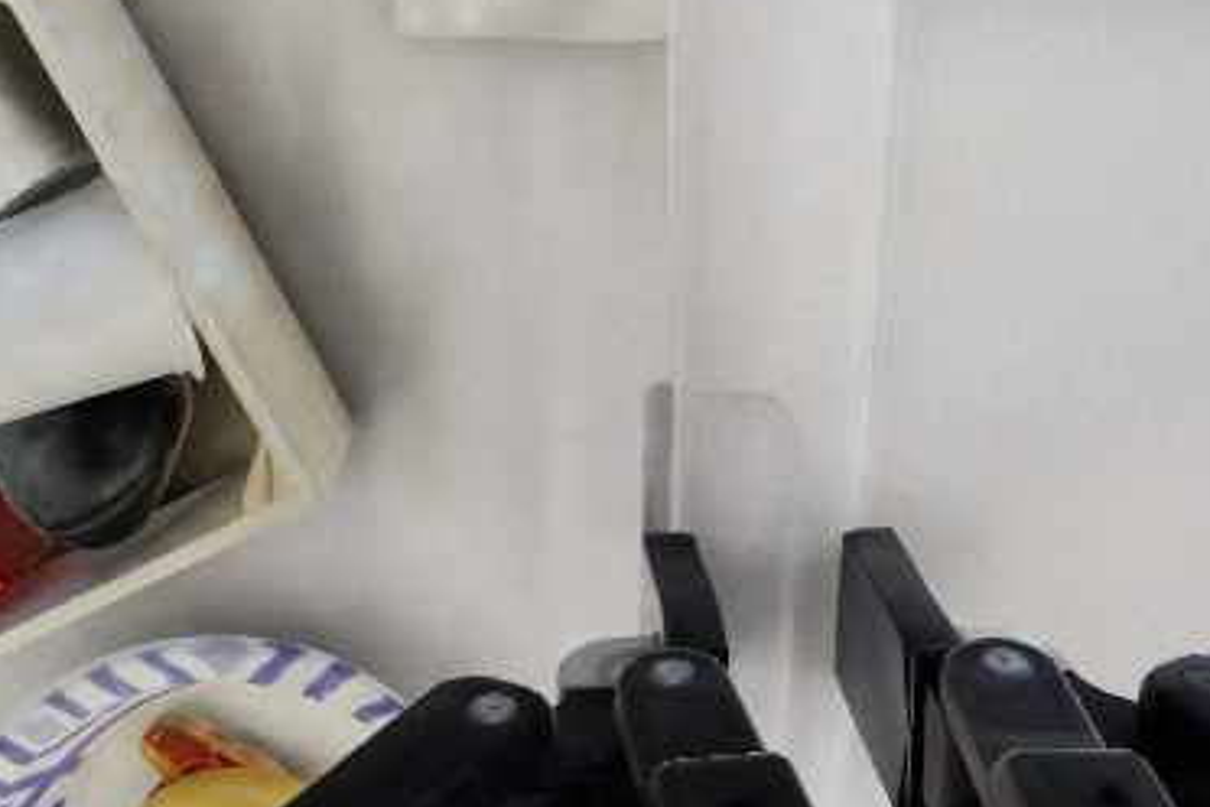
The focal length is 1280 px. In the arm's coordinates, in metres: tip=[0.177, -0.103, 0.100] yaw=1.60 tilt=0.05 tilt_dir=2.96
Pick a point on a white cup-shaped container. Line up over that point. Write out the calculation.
White cup-shaped container: pixel (17, 340)
Going straight down, the gripper lands at: (705, 469)
Error right in the picture ~ -0.135 m
Error up in the picture ~ 0.016 m
Picture right, in the arm's axes = (cos(yaw), sin(yaw)) = (cos(1.60), sin(1.60)) = (-0.029, 1.000)
Picture up, in the arm's axes = (-sin(yaw), cos(yaw)) = (-1.000, -0.029)
Move = error right * picture right + error up * picture up = -0.135 * (-0.029, 1.000) + 0.016 * (-1.000, -0.029) = (-0.012, -0.135) m
New position = tip + move = (0.177, -0.103) + (-0.012, -0.135) = (0.165, -0.238) m
Length of the move = sqrt((-0.012)**2 + (-0.135)**2) = 0.136 m
Lined up already (within 0.02 m)? 0.136 >= 0.02, so no
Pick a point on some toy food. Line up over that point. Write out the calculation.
Toy food: pixel (196, 746)
Going straight down, the gripper lands at: (705, 469)
Error right in the picture ~ -0.125 m
Error up in the picture ~ -0.108 m
Picture right, in the arm's axes = (cos(yaw), sin(yaw)) = (cos(1.60), sin(1.60)) = (-0.029, 1.000)
Picture up, in the arm's axes = (-sin(yaw), cos(yaw)) = (-1.000, -0.029)
Move = error right * picture right + error up * picture up = -0.125 * (-0.029, 1.000) + (-0.108) * (-1.000, -0.029) = (0.112, -0.122) m
New position = tip + move = (0.177, -0.103) + (0.112, -0.122) = (0.289, -0.225) m
Length of the move = sqrt(0.112**2 + (-0.122)**2) = 0.166 m
Lined up already (within 0.02 m)? 0.166 >= 0.02, so no
